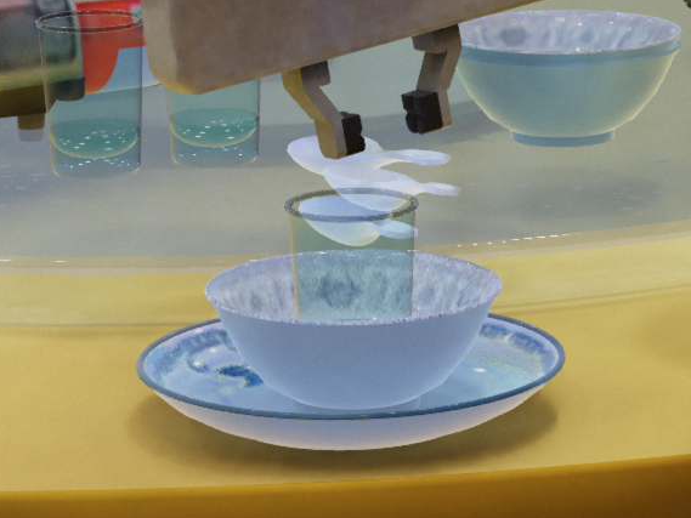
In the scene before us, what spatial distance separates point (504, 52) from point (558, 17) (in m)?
0.10

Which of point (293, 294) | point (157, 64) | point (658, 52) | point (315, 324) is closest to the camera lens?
point (315, 324)

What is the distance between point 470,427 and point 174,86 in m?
0.28

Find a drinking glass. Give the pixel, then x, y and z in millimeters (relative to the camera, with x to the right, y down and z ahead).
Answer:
(101, 66), at (-112, -89, 1634)

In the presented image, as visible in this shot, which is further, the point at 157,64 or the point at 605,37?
the point at 605,37

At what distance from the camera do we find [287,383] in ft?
4.38

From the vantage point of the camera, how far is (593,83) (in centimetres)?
166.7

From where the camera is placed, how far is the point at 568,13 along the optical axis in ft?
5.79

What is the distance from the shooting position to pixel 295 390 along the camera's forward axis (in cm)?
133.6

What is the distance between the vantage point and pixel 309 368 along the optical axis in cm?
132.1

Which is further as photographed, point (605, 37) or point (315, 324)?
point (605, 37)

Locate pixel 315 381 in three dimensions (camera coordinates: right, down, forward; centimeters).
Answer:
(-1.1, 4.6, 132.5)

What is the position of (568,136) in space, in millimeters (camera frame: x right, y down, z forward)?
(107, -59, 1698)

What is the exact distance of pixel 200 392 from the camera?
137.9 centimetres

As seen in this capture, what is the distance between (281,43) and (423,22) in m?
0.07

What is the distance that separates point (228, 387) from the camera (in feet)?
4.56

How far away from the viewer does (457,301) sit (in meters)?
1.38

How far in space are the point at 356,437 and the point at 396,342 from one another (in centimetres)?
3.9
